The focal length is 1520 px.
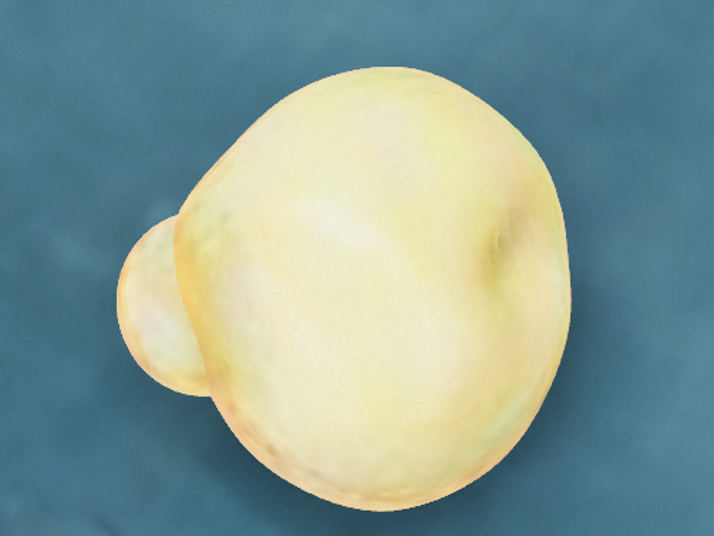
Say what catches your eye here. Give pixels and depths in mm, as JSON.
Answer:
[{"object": "yellow pear", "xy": [359, 364], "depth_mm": 239}]

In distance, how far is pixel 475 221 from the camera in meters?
0.245

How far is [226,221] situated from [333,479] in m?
0.046

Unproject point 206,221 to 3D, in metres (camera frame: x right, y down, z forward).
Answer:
(-0.025, -0.008, 0.251)

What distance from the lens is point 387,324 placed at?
238mm

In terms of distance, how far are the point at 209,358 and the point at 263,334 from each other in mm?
16

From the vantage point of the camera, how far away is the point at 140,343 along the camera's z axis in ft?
0.856

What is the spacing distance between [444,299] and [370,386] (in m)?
0.018

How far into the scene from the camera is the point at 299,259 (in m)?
0.240

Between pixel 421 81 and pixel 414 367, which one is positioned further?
pixel 421 81

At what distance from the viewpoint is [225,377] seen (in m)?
0.253

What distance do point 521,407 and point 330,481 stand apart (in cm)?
3.4

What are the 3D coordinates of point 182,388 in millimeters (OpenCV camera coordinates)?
(-30, 21, 264)

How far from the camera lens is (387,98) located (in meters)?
0.254

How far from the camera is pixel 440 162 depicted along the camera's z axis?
246 mm

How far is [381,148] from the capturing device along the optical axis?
0.245 metres
